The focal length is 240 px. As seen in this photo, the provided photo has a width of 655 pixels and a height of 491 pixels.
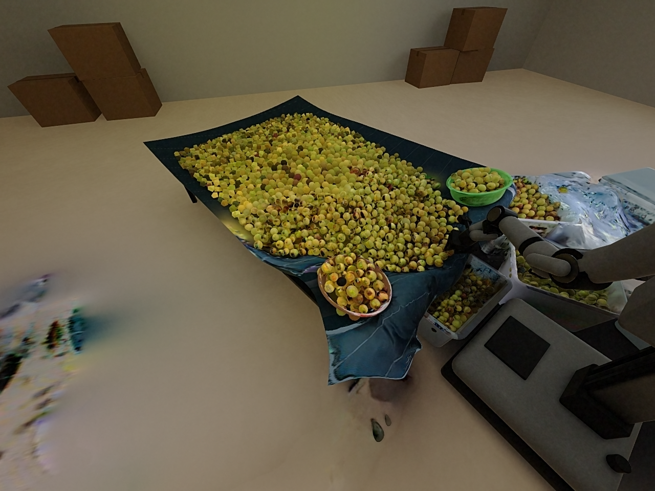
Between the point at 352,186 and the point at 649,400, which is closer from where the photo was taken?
the point at 649,400

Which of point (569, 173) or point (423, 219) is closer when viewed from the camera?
point (423, 219)

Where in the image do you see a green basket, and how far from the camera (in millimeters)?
(483, 198), 1116 millimeters

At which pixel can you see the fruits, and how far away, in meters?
(360, 282), 0.733 meters

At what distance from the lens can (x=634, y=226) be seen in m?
1.274

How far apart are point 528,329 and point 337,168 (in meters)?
1.048

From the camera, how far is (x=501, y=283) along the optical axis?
1.091 meters

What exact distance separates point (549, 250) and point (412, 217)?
56.2cm

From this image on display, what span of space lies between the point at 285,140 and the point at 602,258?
4.508ft

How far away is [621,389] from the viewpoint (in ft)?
2.139

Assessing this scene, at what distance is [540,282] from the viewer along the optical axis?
1119mm

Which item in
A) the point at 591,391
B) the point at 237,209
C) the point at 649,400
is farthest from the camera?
the point at 237,209

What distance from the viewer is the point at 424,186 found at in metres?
1.277

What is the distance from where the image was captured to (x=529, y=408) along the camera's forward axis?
30.77 inches

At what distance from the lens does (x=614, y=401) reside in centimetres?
68.0

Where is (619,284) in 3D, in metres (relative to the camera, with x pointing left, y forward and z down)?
(-1.257, 1.051, 0.169)

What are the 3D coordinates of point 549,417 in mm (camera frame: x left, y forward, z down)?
(-698, 766, 539)

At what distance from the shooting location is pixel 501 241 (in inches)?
53.70

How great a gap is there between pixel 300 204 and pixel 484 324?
960mm
